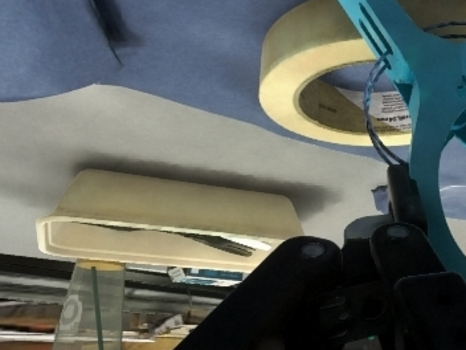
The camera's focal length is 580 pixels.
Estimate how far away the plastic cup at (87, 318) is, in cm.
73.2
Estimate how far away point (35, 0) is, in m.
0.219
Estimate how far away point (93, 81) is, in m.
0.263
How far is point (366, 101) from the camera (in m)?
0.171
